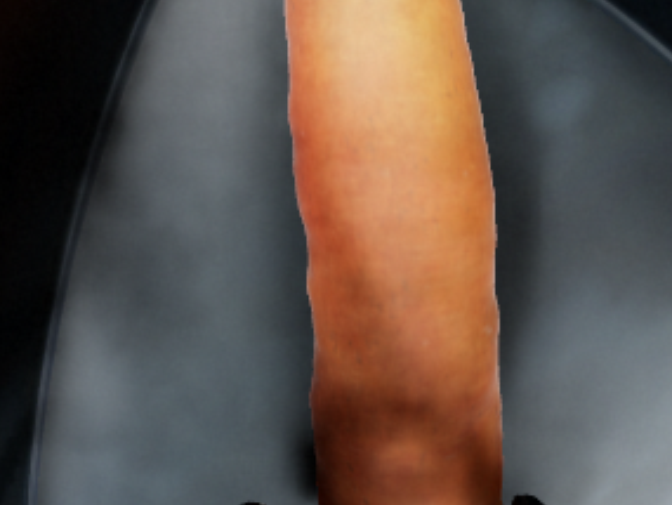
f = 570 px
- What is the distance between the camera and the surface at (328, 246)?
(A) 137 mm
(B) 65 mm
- B
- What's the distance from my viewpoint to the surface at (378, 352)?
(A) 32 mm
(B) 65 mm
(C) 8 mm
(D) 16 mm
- B
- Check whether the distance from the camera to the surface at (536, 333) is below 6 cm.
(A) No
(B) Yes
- A
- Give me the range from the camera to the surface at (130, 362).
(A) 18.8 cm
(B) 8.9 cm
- B
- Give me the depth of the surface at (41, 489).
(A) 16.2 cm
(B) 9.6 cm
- B
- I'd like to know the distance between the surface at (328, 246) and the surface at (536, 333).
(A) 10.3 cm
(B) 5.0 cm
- B
